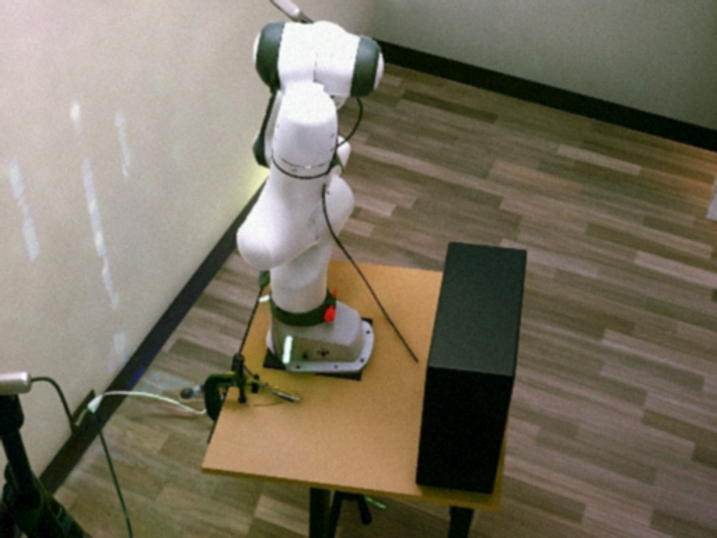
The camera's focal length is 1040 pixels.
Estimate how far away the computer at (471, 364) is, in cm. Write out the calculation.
True size ~ 45.2 cm
Opposite edges: (456, 490), (486, 245)
Size in pixels = sqrt((486 - 456)**2 + (490 - 245)**2) = 247 px
Distance = focal length * true size / size in pixels = 1040 * 45.2 / 247 = 190.3 cm
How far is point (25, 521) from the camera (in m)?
1.469
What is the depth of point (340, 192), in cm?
195.8
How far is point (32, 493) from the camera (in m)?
1.485
